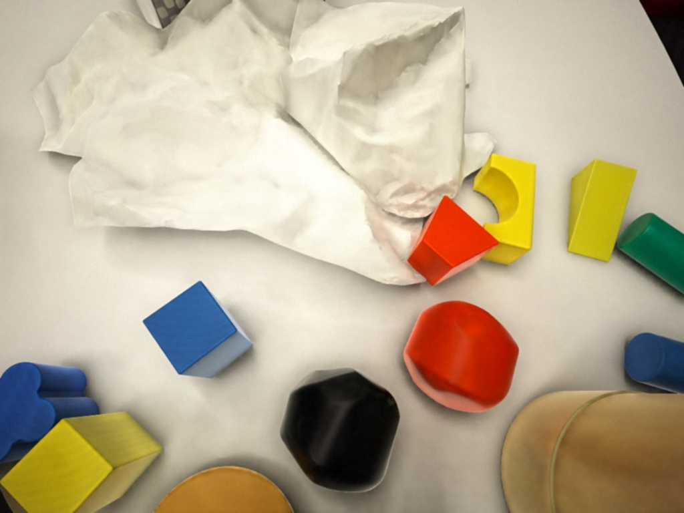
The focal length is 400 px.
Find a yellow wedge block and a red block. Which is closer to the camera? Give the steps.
Yellow wedge block: pixel (589, 199), depth ≈ 26.6 cm
Red block: pixel (471, 379), depth ≈ 18.8 cm
Depths: 18.8 < 26.6
Closer to the camera: red block
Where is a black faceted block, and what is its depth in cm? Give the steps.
Position in the image: (349, 451)
Endpoints: (283, 413), (394, 442)
Size in pixels = sqrt((394 - 283)^2 + (442 - 413)^2) = 115 px
True size ≈ 5.3 cm
Depth = focal length * true size / size in pixels = 400 * 5.3 / 115 = 18.4 cm
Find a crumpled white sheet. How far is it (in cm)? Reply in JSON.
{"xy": [399, 147], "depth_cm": 22.6}
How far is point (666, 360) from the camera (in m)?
0.22
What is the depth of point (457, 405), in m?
0.21
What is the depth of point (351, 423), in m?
0.17
